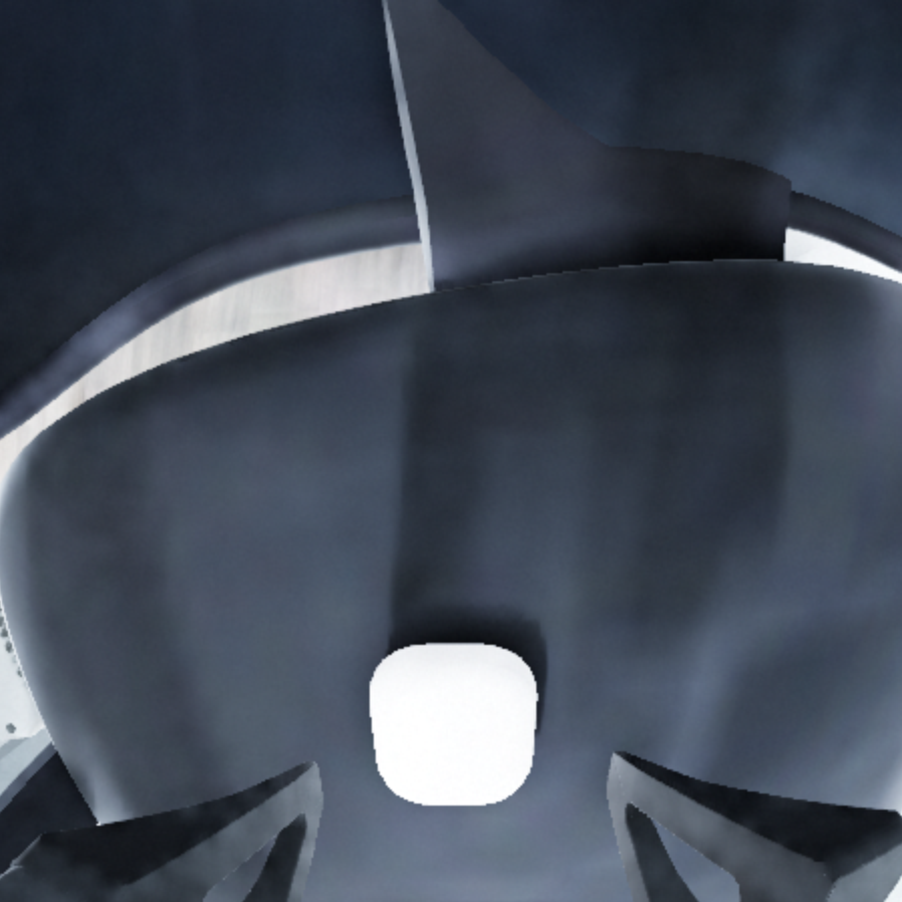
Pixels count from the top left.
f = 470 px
Q: Which is closer, the small white case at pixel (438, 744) or the spot at pixel (607, 818), to the gripper fingertips?
A: Closest is the small white case.
Q: How far in the gripper's pointing direction does the spot at pixel (258, 230) lie beyond the fingertips?
A: 0.063 meters along the approach axis.
Q: Must the end effector translate rightward to align with the spot at pixel (551, 760)? Return a boolean.
A: True
Q: what sideways move puts the gripper in line with the spot at pixel (258, 230)?
A: My estimate is 0.080 meters left.
Q: From this vantage point, how far off is the spot at pixel (551, 760)?
A: I'd say 0.151 meters.
Q: In the gripper frame, how far must I translate up or down so I'm aligned with the spot at pixel (258, 230)?
A: That's 0.171 meters up, gripper frame.
